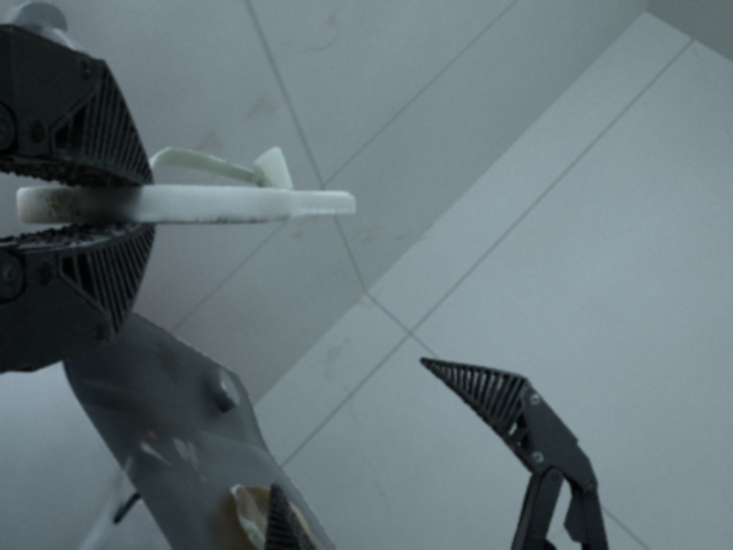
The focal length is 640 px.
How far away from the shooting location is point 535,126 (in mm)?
1975

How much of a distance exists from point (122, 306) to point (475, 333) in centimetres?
166.4

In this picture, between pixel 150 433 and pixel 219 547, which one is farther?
pixel 150 433

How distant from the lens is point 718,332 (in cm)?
170.3

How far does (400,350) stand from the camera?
1.792 metres

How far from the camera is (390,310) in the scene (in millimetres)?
1835

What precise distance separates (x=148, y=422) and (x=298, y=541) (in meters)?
0.369

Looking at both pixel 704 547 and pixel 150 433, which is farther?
pixel 704 547

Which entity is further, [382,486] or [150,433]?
[382,486]

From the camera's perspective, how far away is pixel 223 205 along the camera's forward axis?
0.186 m

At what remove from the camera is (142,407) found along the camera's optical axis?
0.624m

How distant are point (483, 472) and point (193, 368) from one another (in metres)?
1.052

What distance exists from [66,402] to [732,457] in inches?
64.00

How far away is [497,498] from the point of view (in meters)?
1.633

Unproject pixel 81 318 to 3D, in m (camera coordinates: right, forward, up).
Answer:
(-0.064, 0.143, -0.010)

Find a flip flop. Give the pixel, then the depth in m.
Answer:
(303, 203), 0.276 m

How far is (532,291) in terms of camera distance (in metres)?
1.803

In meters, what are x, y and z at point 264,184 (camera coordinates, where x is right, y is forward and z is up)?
(-0.062, 0.387, 0.055)
